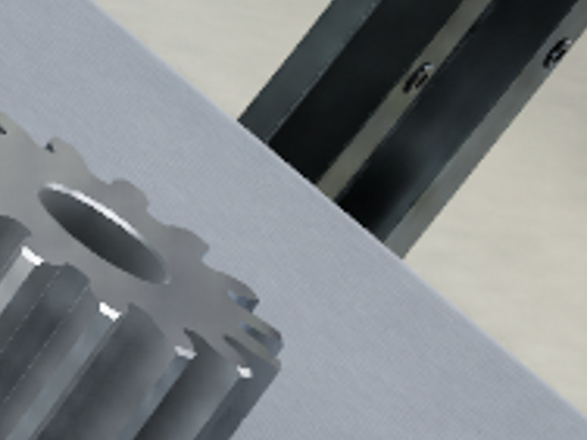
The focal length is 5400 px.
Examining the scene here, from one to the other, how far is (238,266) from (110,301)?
5.28 inches

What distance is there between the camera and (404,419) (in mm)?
618

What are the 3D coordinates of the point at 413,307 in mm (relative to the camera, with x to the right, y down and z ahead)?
(15, 11, 662)

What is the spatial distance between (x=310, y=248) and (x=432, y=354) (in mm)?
21

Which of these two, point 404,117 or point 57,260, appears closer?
point 57,260

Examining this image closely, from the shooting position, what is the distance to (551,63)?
3.392ft

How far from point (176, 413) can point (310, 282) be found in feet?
0.457

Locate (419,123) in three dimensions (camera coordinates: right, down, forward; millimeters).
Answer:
(24, -18, 1029)

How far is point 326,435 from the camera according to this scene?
59.4 cm

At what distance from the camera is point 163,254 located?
1.703 feet

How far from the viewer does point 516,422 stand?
2.120ft

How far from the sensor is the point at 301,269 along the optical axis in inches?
25.39

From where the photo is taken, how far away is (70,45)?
66.7cm

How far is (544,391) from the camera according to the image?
66.6cm

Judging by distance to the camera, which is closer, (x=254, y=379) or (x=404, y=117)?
(x=254, y=379)

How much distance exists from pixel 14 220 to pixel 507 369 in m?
0.174
